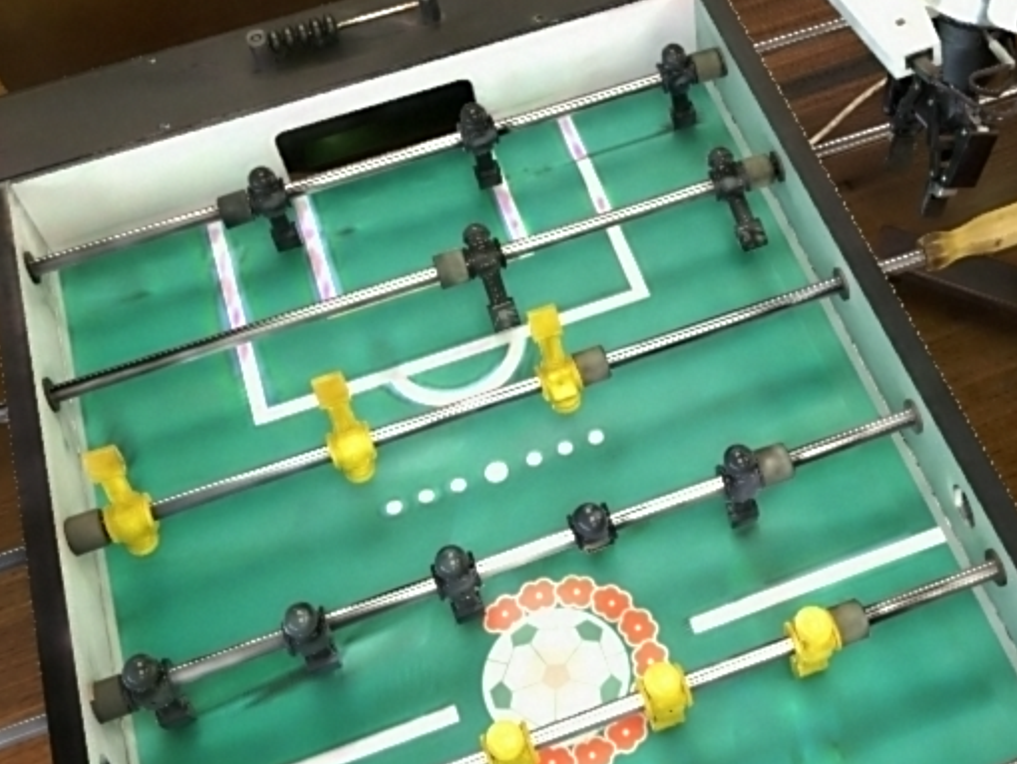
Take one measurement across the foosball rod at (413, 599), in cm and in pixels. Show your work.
True size ≈ 67.5 cm
Opposite edges: (93, 712), (915, 424)
Size in pixels = √((915 − 93)² + (712 − 424)²) = 871 px
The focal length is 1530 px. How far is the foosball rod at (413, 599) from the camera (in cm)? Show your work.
Distance = focal length × true size / size in pixels = 1530 × 67.5 / 871 = 118.6 cm
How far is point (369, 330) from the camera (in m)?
1.439
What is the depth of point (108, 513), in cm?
123.0
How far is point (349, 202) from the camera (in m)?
1.531
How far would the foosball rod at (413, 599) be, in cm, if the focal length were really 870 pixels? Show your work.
Distance = focal length × true size / size in pixels = 870 × 67.5 / 871 = 67.4 cm
